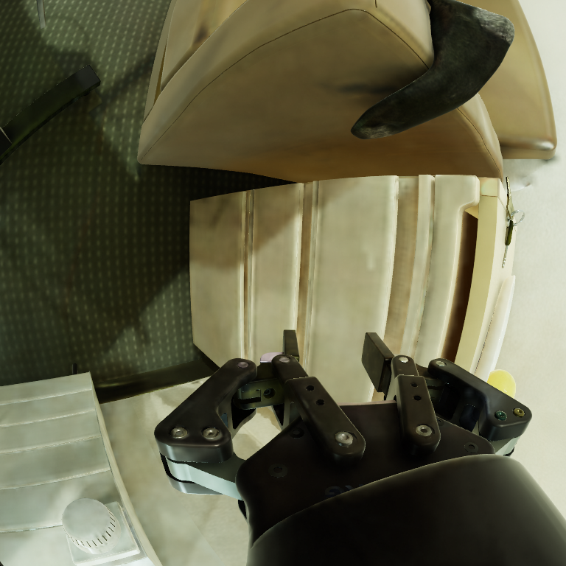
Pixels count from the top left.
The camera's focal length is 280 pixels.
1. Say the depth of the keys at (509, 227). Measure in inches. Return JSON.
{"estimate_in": 9.9}
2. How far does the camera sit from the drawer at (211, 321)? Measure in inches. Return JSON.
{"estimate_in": 24.2}
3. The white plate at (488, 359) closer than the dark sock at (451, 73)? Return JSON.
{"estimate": false}
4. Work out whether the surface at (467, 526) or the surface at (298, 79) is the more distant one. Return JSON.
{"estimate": "surface at (298, 79)"}
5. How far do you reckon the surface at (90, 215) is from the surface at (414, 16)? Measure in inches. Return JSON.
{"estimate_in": 28.8}
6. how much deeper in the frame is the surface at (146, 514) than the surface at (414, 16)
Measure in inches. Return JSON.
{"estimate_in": 6.7}
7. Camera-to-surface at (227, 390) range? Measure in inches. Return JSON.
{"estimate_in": 3.8}
